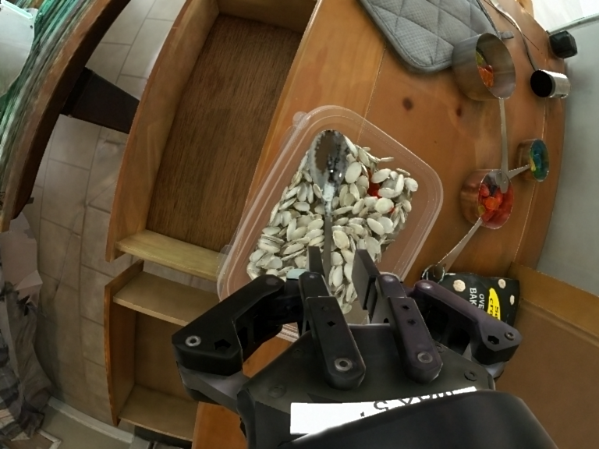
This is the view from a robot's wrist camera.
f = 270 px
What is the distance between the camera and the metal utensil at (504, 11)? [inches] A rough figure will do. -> 10 inches.
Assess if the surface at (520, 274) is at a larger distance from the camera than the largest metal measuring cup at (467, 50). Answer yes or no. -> Yes.
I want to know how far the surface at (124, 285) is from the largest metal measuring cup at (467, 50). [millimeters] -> 620 millimeters.
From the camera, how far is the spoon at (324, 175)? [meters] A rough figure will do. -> 0.22 meters.
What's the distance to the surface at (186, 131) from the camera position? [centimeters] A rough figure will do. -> 46 centimeters.
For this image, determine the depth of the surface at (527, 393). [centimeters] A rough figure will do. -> 22 centimeters.
